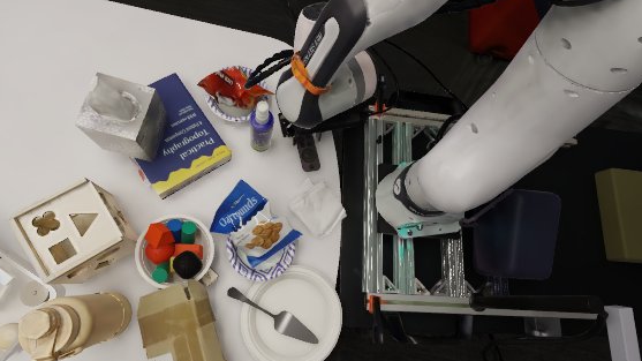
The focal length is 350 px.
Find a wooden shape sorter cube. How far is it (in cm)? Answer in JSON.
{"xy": [77, 232], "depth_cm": 63.6}
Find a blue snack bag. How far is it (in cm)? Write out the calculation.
Pixel: (244, 210)
Edges: (222, 203), (280, 250)
Apparent size = sqrt((280 - 222)^2 + (250 - 203)^2) = 75 px
Real size ≈ 16.7 cm
Distance = focal length * real size / apparent size = 350 * 16.7 / 75 = 77.9 cm
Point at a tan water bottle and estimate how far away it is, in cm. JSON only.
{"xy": [102, 314], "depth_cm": 59.3}
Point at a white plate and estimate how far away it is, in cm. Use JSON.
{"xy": [317, 291], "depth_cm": 81.0}
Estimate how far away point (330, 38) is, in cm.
43.4
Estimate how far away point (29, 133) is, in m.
0.787
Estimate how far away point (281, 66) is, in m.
0.532
